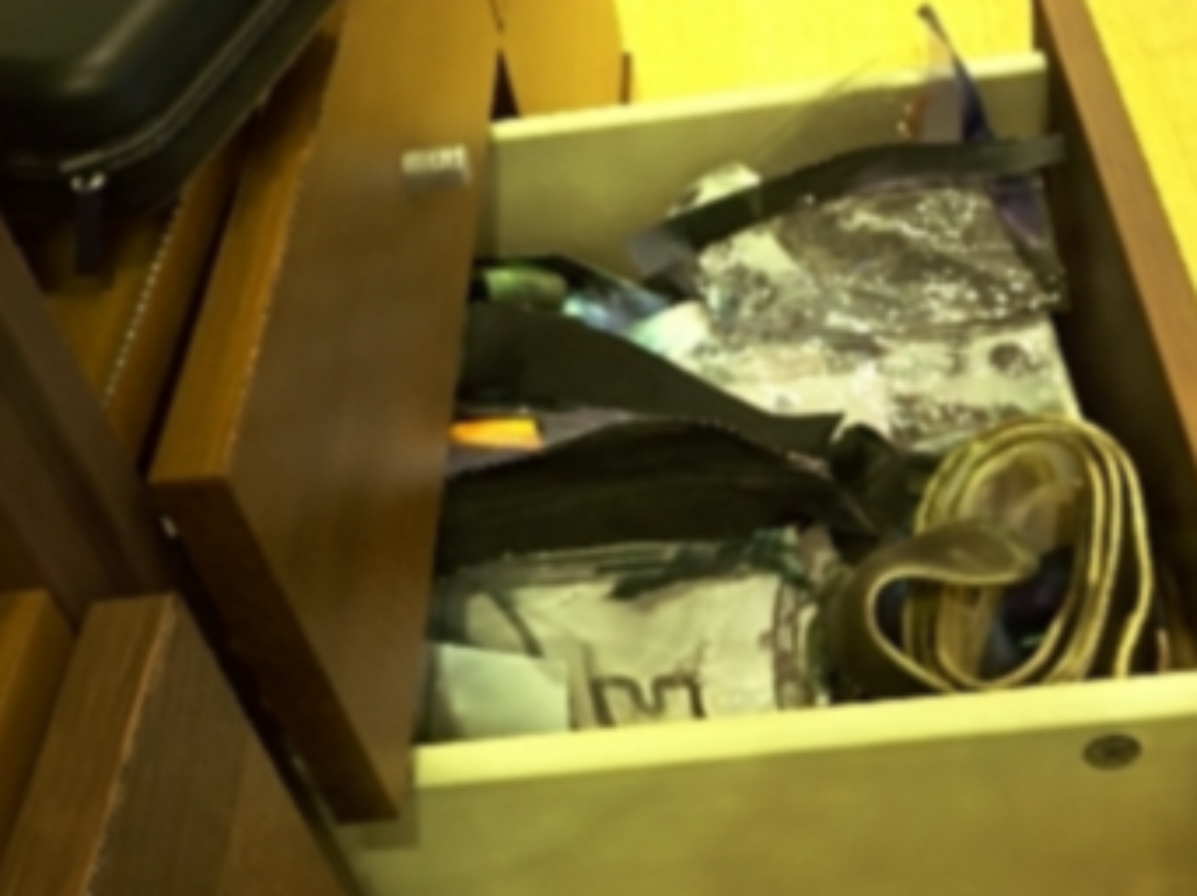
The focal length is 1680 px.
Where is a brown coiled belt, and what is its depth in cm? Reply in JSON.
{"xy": [1030, 491], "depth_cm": 53.3}
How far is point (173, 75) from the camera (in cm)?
34.9
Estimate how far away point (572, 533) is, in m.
0.481
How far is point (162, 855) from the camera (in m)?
0.277
